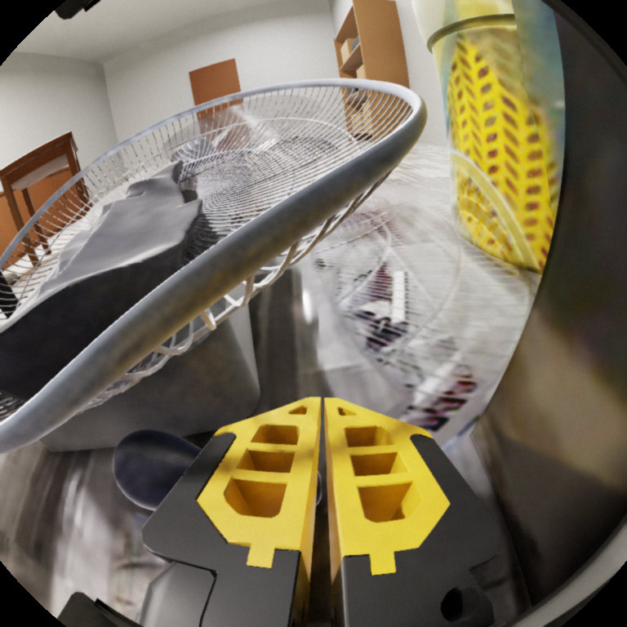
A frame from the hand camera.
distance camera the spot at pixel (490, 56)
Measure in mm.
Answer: 115 mm.
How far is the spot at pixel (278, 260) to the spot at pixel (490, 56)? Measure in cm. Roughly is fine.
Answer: 28 cm.
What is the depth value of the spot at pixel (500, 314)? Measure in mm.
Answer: 166 mm.
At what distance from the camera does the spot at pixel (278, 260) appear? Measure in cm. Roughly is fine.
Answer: 28 cm.
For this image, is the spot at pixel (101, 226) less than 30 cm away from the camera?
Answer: Yes.
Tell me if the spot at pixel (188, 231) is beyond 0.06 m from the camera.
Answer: Yes.
